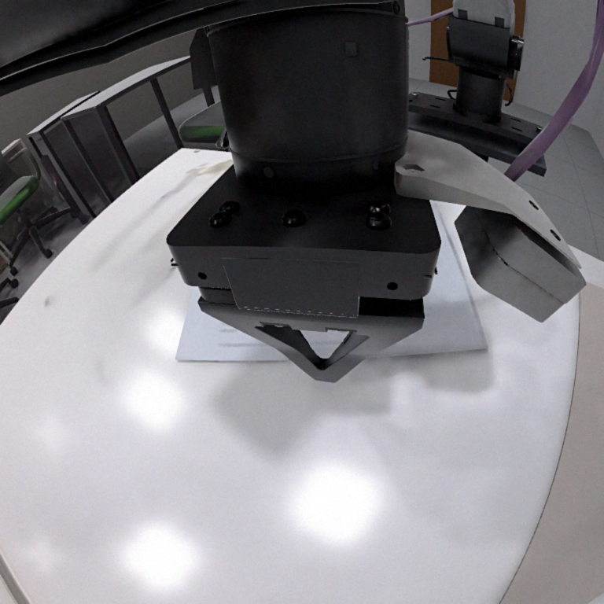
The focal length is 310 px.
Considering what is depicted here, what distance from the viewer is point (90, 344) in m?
0.22

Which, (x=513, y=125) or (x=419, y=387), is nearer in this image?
(x=419, y=387)

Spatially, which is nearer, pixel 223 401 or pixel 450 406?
pixel 450 406

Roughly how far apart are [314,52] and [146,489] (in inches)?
8.62

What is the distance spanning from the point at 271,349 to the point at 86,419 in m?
0.15

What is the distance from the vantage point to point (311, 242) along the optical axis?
0.06 m

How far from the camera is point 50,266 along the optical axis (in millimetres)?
302

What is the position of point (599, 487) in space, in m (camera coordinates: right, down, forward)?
(0.183, 0.115, 0.105)

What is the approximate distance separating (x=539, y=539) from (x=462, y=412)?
0.314 ft

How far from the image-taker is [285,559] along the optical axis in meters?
0.12

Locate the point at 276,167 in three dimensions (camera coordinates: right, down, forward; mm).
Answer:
(-7, -34, 75)

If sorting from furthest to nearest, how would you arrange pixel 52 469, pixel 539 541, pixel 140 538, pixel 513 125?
pixel 513 125
pixel 52 469
pixel 140 538
pixel 539 541

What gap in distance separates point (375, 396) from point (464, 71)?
14.65 inches

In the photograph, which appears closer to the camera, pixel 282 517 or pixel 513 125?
pixel 282 517

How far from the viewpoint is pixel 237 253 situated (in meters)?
0.07

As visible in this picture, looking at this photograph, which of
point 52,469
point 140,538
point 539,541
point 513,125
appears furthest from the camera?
point 513,125

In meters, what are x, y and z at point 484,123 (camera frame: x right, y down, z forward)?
(0.223, -0.217, 0.294)

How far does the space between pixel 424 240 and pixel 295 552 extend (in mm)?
160

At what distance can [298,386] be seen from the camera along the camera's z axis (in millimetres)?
184

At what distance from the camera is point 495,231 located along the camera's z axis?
0.08 m

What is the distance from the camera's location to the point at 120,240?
300mm

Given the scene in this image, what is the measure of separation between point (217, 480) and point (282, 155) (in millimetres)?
167

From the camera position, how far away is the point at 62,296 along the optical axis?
0.868ft
